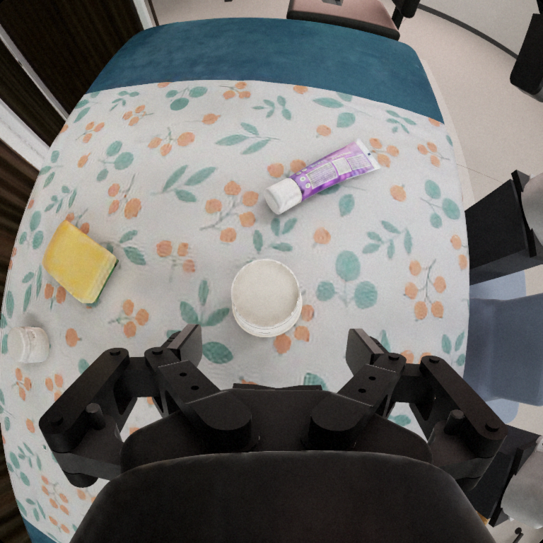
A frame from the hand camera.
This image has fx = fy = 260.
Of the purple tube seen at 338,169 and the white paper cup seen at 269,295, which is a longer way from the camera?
purple tube
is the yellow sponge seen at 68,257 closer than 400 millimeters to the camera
yes
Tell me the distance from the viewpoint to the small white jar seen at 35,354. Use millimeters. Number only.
236
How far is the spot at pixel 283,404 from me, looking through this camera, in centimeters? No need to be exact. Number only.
7
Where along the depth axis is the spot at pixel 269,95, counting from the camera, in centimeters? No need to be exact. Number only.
35
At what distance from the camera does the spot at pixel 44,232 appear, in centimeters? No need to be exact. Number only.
30
